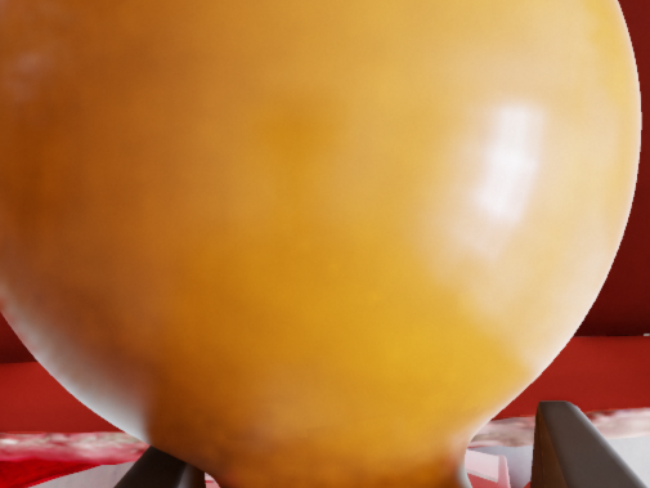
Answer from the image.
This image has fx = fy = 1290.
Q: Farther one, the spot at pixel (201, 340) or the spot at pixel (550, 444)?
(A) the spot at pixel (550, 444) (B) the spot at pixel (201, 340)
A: (A)
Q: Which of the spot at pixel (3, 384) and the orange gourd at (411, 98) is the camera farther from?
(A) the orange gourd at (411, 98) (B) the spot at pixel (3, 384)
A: (B)
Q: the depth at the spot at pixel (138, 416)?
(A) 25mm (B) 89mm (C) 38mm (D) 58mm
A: (B)
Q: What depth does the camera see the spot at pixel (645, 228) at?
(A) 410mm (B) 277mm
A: (B)
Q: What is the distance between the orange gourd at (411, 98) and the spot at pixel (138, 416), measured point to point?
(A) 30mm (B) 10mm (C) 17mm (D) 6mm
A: (A)
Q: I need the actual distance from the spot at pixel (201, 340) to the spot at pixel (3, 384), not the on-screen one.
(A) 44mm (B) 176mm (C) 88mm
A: (B)
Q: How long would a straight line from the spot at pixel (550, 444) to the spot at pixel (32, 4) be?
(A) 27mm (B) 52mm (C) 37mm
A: (B)
